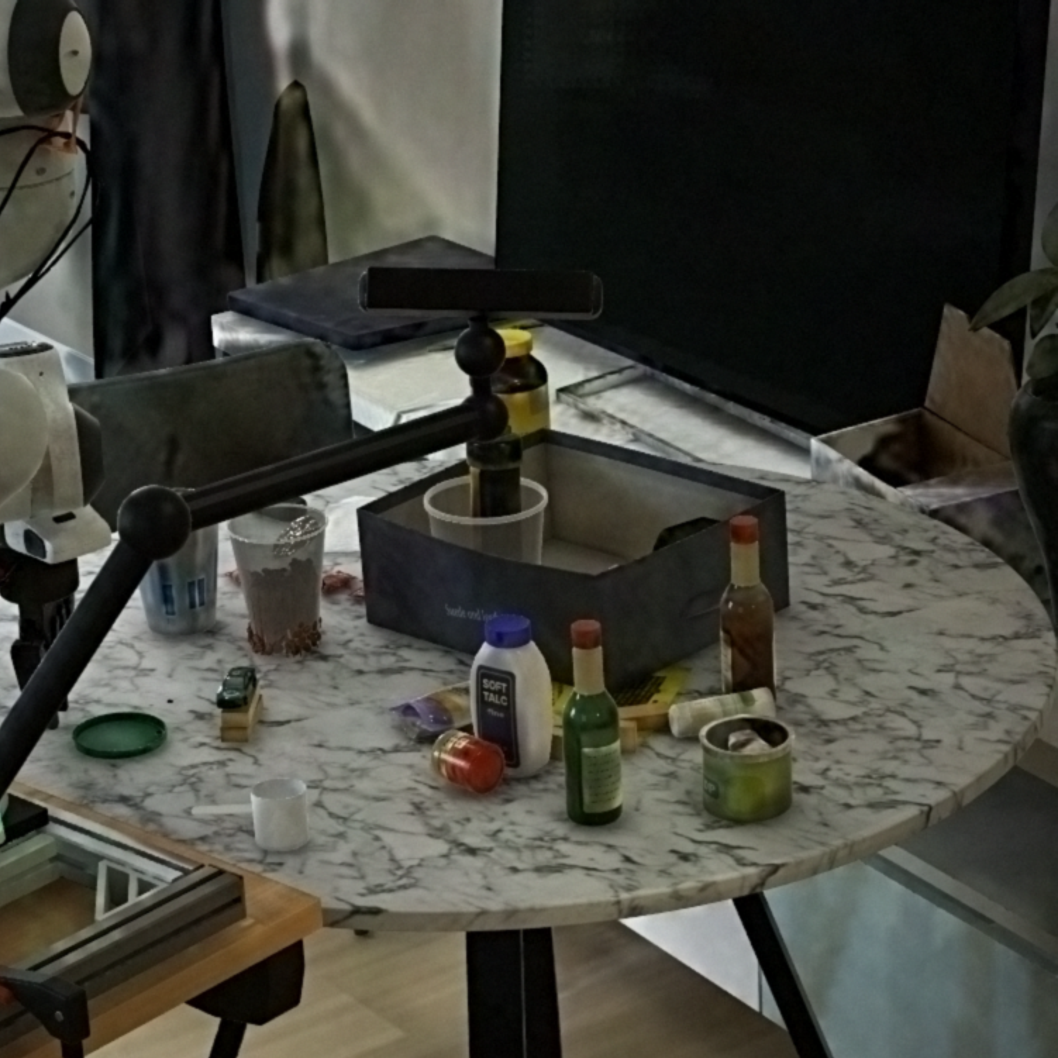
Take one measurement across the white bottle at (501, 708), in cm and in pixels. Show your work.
Physical size: about 7.3 cm
Opposite edges: (470, 709), (551, 707)
Size in the image = sqrt((551 - 470)^2 + (709 - 707)^2) = 81 px
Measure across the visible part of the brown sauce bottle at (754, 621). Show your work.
Physical size: about 4.9 cm
Opposite edges: (719, 623), (774, 621)
Size in the image = sqrt((774 - 719)^2 + (623 - 621)^2) = 55 px
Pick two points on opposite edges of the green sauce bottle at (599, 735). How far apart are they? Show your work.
Physical size: about 4.7 cm
Opposite edges: (563, 737), (619, 735)
Size in the image = sqrt((619 - 563)^2 + (737 - 735)^2) = 56 px
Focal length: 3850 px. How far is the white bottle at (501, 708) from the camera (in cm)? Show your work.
Depth = focal length * physical size / size in the image = 3850 * 7.3 / 81 = 347.0 cm
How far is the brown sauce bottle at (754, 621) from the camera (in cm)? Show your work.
Depth = focal length * physical size / size in the image = 3850 * 4.9 / 55 = 343.0 cm
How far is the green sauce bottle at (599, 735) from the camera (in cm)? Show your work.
Depth = focal length * physical size / size in the image = 3850 * 4.7 / 56 = 323.1 cm
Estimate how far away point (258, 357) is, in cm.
436.0
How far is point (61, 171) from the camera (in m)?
3.209
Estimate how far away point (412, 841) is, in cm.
325.6
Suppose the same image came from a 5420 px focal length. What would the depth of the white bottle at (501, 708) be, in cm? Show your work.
Depth = focal length * physical size / size in the image = 5420 * 7.3 / 81 = 488.5 cm
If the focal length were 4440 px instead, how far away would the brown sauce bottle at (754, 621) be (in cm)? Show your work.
Depth = focal length * physical size / size in the image = 4440 * 4.9 / 55 = 395.6 cm
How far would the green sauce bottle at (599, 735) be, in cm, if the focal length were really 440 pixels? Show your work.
Depth = focal length * physical size / size in the image = 440 * 4.7 / 56 = 36.9 cm
